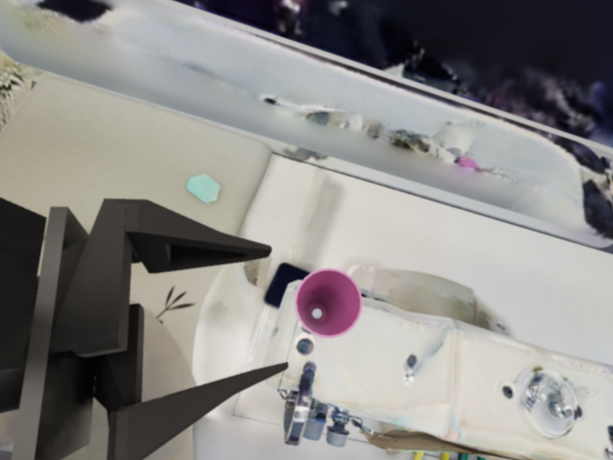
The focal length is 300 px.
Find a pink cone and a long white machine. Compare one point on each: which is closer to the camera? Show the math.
Pink cone: at (325, 297), depth ≈ 20.8 cm
Long white machine: at (598, 424), depth ≈ 26.9 cm
Compare the depths: 20.8 < 26.9
Answer: pink cone
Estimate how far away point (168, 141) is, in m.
0.513
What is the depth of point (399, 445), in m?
0.262
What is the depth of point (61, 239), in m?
0.129
